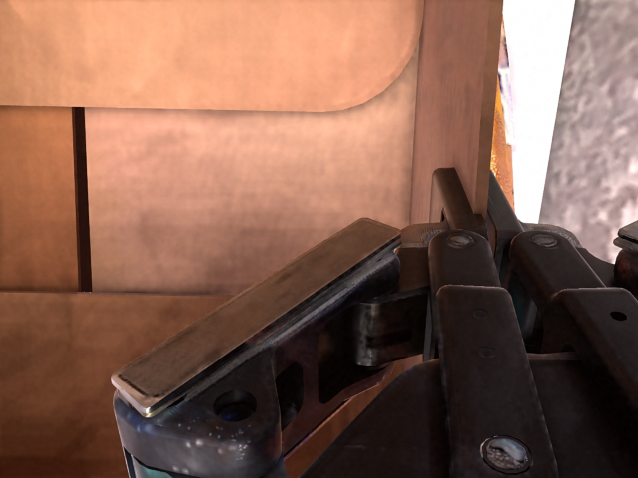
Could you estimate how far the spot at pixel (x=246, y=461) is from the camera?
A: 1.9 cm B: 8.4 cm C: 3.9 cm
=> B
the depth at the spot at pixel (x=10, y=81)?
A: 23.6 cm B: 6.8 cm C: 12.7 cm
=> A
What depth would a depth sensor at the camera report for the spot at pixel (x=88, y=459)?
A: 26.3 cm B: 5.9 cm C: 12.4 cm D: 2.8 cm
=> A
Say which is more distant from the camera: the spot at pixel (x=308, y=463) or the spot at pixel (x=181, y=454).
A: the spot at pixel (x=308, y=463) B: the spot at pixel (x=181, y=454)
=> A
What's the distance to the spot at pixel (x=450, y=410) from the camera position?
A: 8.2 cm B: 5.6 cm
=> A
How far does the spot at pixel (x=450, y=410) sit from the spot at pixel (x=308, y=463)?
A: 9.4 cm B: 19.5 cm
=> B
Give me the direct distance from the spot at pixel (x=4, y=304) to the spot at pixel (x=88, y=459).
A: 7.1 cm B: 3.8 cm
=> A
